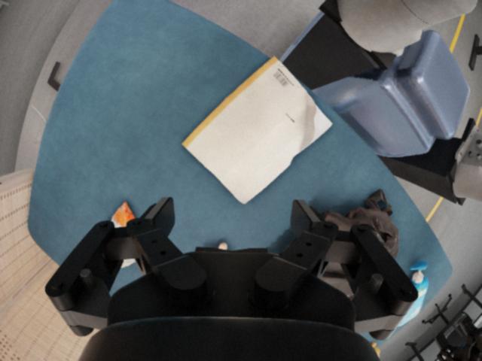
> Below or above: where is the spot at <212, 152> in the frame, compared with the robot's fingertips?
In the frame, the spot at <212, 152> is above the robot's fingertips.
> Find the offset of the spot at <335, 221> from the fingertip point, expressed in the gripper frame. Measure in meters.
That's 0.162 meters to the right, 0.089 meters down and 0.133 meters forward.
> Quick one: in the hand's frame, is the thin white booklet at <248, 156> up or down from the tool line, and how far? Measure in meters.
Shift 0.003 meters up to line up.
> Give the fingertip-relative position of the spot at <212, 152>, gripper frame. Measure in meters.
0.036 meters to the left, 0.011 meters up and 0.192 meters forward, relative to the hand.
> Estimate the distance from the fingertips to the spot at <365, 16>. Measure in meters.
That's about 0.349 meters.
